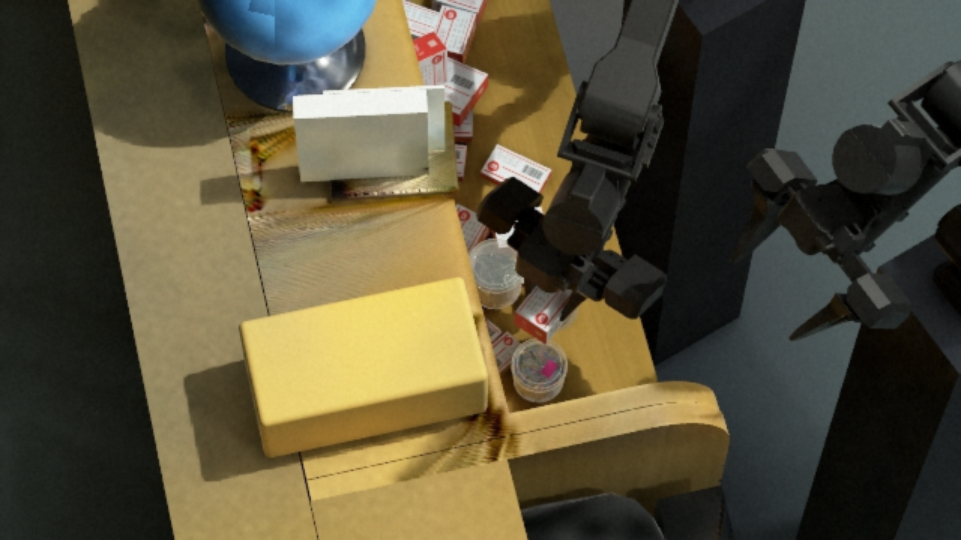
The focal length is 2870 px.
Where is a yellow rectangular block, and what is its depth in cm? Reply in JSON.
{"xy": [332, 362], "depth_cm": 243.6}
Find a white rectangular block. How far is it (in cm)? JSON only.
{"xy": [395, 137], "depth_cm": 252.3}
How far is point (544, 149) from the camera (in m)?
2.976
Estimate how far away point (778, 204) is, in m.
2.513
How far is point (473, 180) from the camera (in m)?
2.960
